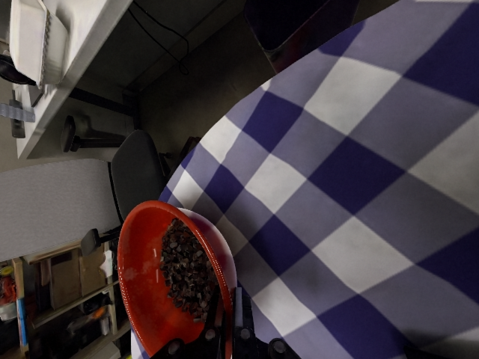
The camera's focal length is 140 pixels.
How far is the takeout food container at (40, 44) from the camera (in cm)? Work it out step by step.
True size ≈ 14.8 cm
Edges: (9, 44), (65, 44)
Apparent size = 65 - 9 = 56 px
Depth = focal length * true size / apparent size = 140 * 14.8 / 56 = 37.0 cm
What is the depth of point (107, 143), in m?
0.83
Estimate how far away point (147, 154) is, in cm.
71.5
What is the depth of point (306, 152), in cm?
12.0
